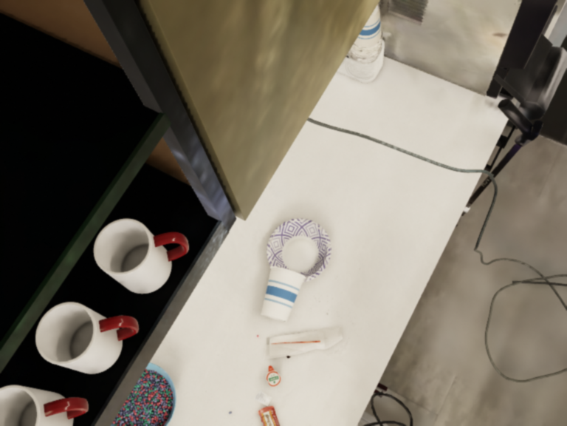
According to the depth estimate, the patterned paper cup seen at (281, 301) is 1.40 m from the camera.
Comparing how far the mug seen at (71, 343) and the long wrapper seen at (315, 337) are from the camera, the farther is the long wrapper.
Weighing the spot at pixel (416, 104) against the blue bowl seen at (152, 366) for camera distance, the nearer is the blue bowl seen at (152, 366).
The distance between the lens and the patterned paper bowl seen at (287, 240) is 1.52 m.
